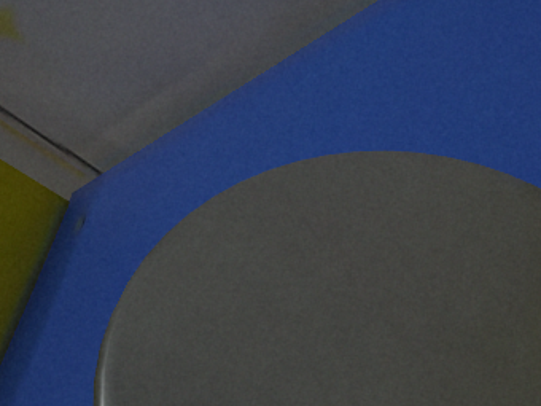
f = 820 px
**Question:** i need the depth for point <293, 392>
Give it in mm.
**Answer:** roughly 75 mm

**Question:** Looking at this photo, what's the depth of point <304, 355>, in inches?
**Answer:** roughly 3.1 in

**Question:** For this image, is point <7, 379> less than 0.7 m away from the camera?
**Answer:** yep

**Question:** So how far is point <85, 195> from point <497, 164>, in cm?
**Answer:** roughly 32.3 cm

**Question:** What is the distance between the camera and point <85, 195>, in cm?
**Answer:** roughly 50.6 cm

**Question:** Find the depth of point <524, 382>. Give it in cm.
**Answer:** roughly 7.4 cm

